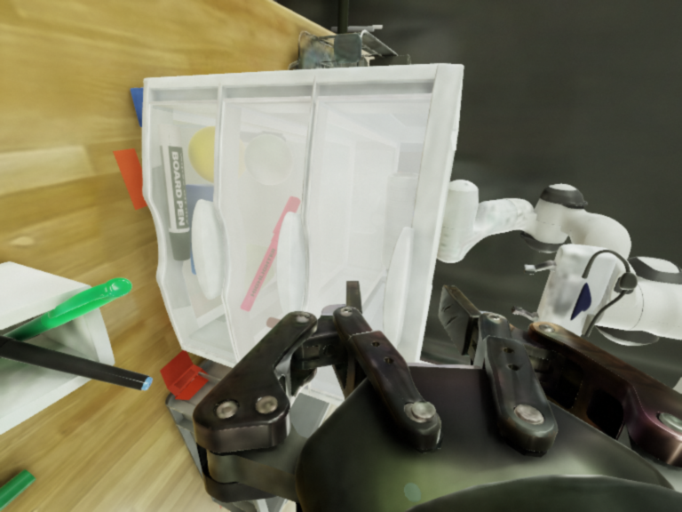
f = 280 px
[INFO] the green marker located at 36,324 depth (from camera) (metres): 0.182
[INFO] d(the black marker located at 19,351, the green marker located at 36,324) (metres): 0.019
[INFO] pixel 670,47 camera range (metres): 0.763
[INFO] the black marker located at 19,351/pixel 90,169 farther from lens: pixel 90,169
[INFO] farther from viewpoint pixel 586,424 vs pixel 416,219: pixel 416,219
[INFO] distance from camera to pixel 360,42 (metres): 0.456
